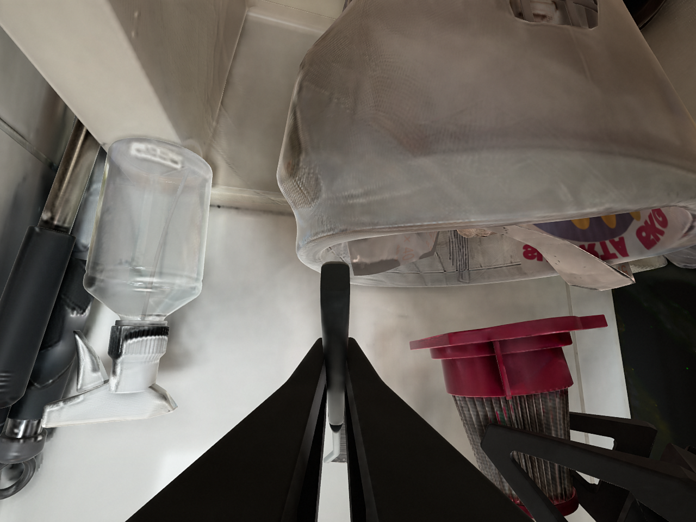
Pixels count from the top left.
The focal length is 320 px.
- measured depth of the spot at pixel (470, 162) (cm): 14
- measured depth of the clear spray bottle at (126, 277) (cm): 22
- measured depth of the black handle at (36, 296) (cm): 22
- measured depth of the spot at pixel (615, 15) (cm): 15
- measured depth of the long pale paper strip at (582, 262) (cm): 26
